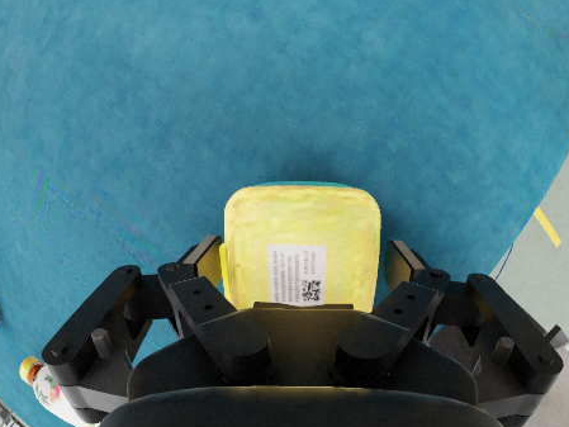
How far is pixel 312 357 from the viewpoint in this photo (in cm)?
6.1

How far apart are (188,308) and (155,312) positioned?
0.134ft

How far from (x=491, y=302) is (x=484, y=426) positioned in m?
0.071

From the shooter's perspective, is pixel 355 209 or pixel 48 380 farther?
pixel 48 380

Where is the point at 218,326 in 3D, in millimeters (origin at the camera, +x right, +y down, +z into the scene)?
(-15, 25, 60)

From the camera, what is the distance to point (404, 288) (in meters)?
0.079

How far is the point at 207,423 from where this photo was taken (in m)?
0.020

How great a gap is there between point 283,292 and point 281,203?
0.042m

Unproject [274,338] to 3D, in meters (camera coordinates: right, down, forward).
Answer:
(-0.003, 0.032, 0.068)

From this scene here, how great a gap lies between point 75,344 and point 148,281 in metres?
0.046

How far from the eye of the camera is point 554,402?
15.2cm

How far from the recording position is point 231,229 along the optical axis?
12.1cm

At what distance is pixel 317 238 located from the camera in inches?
4.71

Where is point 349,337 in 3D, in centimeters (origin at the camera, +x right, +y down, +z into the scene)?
(1.3, 2.7, 5.6)

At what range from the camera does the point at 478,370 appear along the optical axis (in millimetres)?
58

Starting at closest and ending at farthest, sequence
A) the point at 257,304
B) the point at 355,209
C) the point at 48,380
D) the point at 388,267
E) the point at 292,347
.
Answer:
the point at 292,347
the point at 257,304
the point at 355,209
the point at 388,267
the point at 48,380

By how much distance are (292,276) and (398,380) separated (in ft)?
0.254

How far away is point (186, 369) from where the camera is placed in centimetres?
5.6

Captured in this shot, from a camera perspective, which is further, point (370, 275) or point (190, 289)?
point (370, 275)

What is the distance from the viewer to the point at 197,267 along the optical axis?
11.1 centimetres

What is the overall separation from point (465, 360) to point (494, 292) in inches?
12.45

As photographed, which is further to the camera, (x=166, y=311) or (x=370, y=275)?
(x=370, y=275)

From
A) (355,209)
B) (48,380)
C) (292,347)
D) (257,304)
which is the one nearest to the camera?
(292,347)
